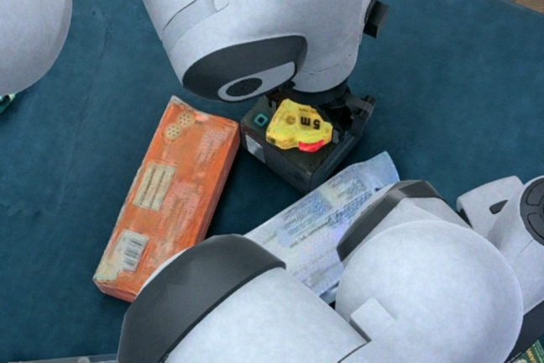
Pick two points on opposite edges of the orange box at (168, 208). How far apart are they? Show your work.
Real size ≈ 22.6 cm
Endpoints: (129, 301), (209, 114)
Apparent size = √((209 - 129)² + (301 - 114)²) = 203 px
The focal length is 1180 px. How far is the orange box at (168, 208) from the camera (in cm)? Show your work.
Depth = focal length × real size / apparent size = 1180 × 22.6 / 203 = 131.4 cm
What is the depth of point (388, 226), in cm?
80.7
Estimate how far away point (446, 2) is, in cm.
144.6
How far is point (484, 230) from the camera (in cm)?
109.6
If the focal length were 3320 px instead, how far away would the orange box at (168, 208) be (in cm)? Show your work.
Depth = focal length × real size / apparent size = 3320 × 22.6 / 203 = 369.6 cm
